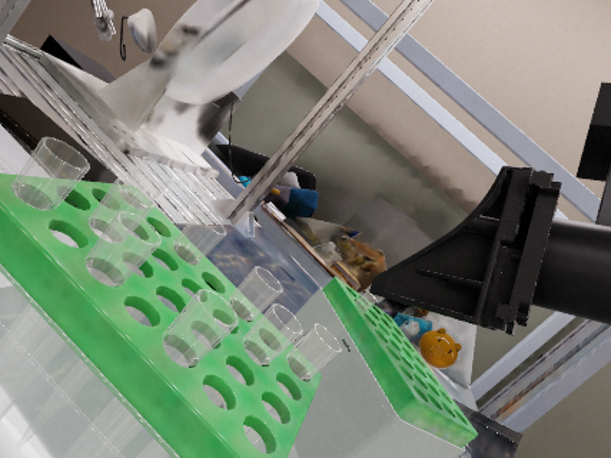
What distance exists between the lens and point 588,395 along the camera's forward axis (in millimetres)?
1687

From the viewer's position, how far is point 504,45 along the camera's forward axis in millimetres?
1929

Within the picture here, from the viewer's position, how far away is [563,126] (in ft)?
6.095

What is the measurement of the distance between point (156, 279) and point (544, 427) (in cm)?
200.7

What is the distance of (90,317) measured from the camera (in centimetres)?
11.7

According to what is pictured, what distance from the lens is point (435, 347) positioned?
1.473 metres

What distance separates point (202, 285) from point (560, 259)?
20.2 cm

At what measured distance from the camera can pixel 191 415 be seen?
0.371 ft

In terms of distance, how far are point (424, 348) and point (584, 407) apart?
0.740 metres

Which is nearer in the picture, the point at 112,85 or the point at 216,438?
the point at 216,438

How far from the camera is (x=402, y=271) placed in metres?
0.309

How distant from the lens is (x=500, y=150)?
1921 mm

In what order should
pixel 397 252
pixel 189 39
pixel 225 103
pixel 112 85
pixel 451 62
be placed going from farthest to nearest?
pixel 451 62, pixel 397 252, pixel 225 103, pixel 112 85, pixel 189 39

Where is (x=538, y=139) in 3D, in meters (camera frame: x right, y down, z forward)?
(0.977, -0.374, 1.881)

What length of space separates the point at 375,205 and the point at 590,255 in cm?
161.3

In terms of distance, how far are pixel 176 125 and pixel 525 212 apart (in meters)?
0.665

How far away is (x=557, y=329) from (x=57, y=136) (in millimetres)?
1850

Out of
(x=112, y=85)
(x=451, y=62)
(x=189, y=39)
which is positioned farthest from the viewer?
(x=451, y=62)

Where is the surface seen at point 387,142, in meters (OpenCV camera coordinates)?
(0.368, -0.391, 2.023)

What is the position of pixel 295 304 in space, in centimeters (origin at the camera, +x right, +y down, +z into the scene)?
(-1.6, 11.6, 68.0)

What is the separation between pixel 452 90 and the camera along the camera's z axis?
56.35 inches

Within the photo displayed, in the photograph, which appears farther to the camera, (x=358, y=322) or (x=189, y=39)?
(x=189, y=39)

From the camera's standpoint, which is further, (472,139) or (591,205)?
(472,139)
